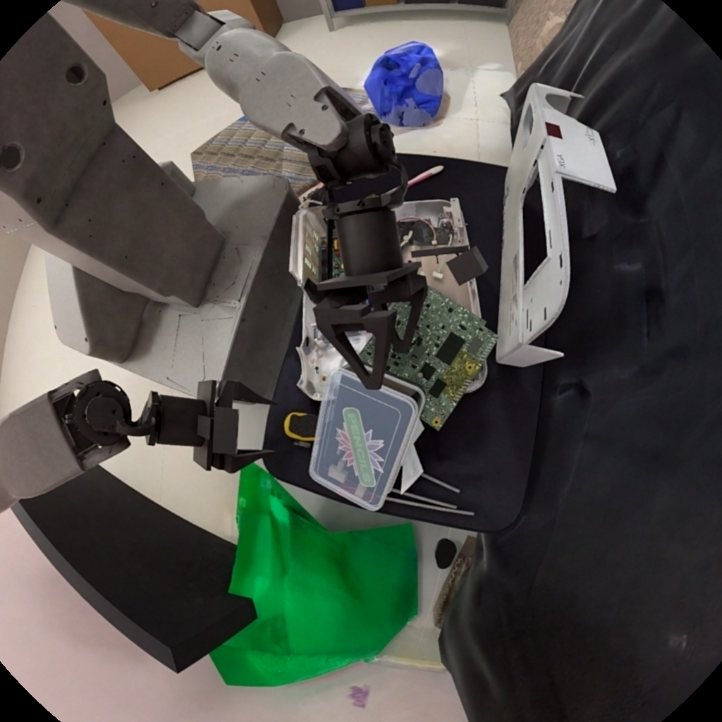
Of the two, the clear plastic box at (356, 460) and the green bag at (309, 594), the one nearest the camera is the clear plastic box.
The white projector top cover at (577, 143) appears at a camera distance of 22 cm.
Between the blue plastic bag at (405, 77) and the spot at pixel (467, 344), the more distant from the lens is the blue plastic bag at (405, 77).
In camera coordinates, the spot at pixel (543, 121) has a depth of 23 cm.
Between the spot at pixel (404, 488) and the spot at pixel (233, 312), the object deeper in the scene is the spot at pixel (233, 312).
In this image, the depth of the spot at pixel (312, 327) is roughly 50 cm.
